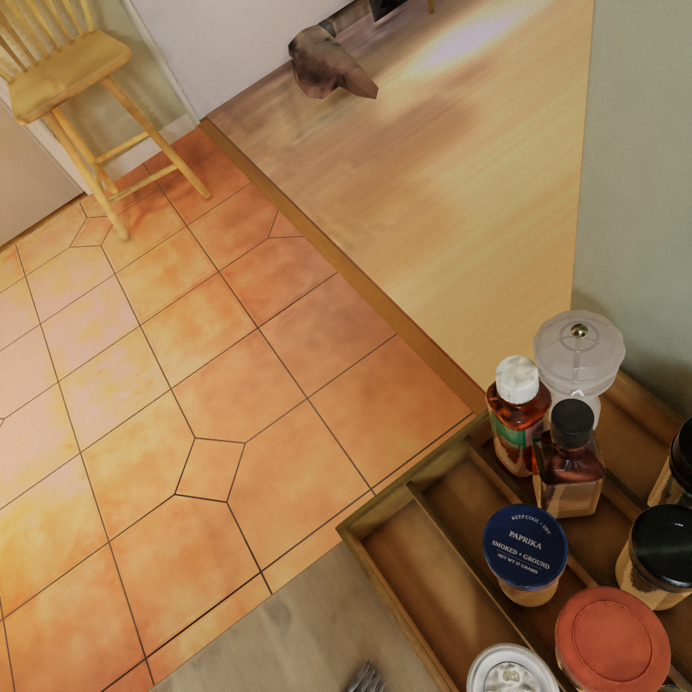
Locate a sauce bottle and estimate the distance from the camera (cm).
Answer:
(561, 489), 38.3 cm

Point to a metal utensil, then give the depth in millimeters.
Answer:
(359,689), 420 millimeters

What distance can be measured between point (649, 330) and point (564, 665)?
9.12 inches

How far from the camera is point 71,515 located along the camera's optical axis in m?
1.713

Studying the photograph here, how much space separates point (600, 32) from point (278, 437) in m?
1.480

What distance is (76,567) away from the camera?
5.289 feet

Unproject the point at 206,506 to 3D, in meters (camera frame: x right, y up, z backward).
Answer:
(-0.407, -0.468, -1.595)

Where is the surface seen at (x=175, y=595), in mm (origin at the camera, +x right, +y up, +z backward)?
(-462, -674, -1480)

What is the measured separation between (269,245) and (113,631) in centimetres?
136.6

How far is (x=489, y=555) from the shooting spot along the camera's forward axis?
344 millimetres

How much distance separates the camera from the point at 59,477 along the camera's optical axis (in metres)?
1.808

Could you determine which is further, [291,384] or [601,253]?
[291,384]

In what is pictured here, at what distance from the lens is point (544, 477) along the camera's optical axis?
375 mm

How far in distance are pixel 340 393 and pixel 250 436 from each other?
308 mm

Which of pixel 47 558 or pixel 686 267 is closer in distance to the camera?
pixel 686 267

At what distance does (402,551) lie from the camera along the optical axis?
1.523ft

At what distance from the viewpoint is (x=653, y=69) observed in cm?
26.1

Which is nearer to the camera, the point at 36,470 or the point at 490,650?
the point at 490,650

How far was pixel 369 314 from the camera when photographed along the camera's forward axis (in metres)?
1.799
